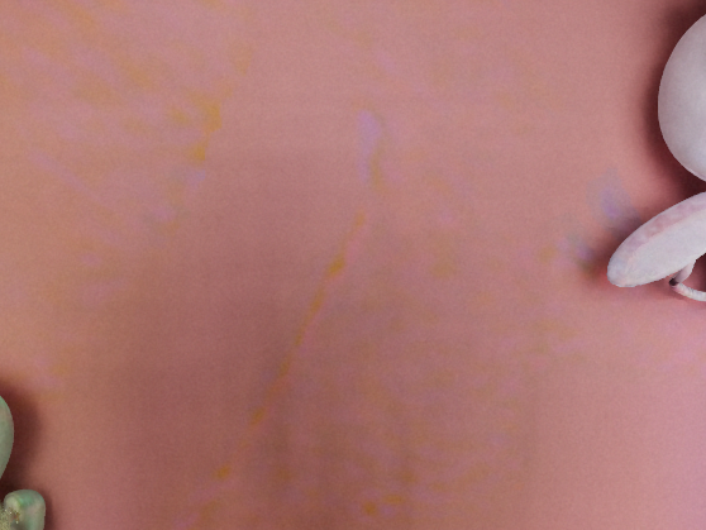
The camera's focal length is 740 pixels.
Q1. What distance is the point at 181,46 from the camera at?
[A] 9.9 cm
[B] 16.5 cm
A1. [B] 16.5 cm

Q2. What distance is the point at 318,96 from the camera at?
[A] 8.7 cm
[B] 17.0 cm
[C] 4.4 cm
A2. [B] 17.0 cm

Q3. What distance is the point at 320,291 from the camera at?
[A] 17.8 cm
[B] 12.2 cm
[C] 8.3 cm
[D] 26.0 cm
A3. [A] 17.8 cm

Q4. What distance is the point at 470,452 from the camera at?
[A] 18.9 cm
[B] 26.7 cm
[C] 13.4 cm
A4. [A] 18.9 cm

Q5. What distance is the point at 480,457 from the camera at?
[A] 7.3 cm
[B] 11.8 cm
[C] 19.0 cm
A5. [C] 19.0 cm

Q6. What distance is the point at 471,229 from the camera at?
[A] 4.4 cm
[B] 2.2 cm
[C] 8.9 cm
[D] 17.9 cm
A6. [D] 17.9 cm

